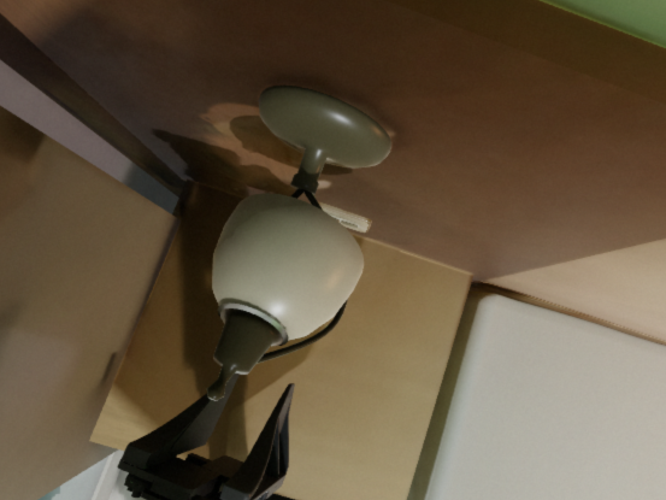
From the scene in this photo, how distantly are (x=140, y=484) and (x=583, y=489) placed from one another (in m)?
0.697

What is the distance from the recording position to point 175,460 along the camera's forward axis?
416 millimetres

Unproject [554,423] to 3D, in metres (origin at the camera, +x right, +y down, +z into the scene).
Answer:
(0.373, 0.292, 0.763)

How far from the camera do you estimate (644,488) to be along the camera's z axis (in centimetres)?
74.5

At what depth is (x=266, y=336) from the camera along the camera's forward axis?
340 millimetres

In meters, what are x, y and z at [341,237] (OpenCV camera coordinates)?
(0.009, -0.007, 0.351)

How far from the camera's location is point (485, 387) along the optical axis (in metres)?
0.774

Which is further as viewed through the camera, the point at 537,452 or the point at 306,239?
the point at 537,452

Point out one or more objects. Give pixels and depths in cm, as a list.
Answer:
- wall lamp mount (354, 134): 34.2 cm
- white wall lamp shade (281, 284): 33.0 cm

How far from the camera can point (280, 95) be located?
343 mm

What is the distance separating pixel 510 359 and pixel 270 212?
59.3 cm

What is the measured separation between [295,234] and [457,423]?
1.881 feet

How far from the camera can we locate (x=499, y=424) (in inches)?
30.12

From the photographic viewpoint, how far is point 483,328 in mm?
792

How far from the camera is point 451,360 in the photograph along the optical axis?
2.825 ft

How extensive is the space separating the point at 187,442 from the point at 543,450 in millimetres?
595

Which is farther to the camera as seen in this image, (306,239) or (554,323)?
(554,323)
